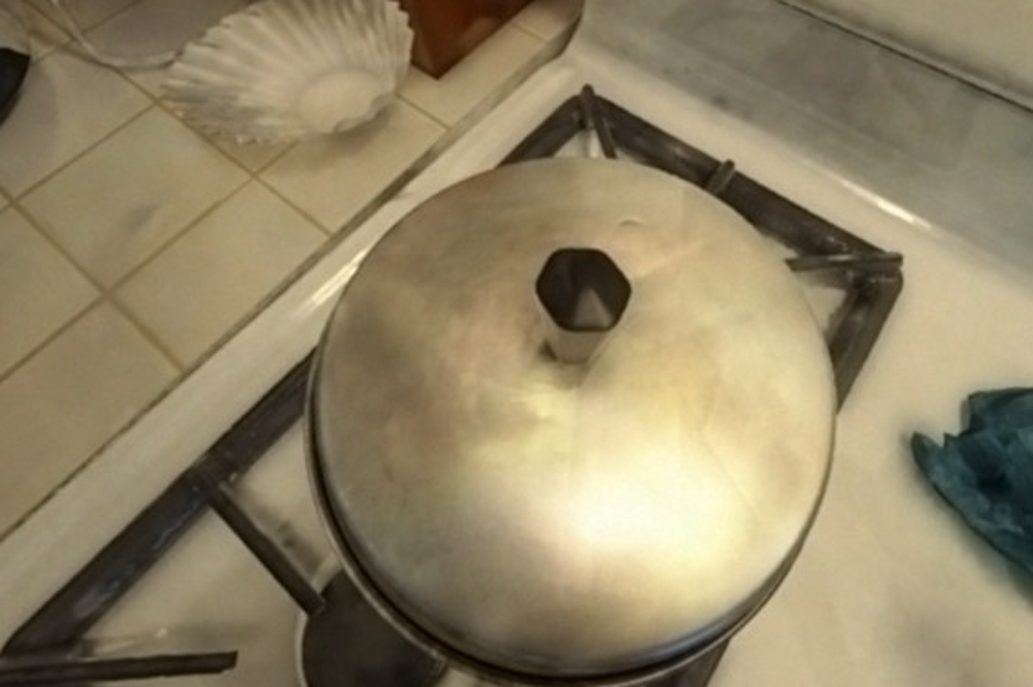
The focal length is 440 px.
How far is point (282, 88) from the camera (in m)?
0.317
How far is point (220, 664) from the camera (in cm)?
18.0
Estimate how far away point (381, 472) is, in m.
0.111
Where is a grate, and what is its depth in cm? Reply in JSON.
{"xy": [882, 295], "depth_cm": 26.8}
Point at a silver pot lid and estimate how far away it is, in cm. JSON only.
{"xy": [567, 337], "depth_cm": 9.6}
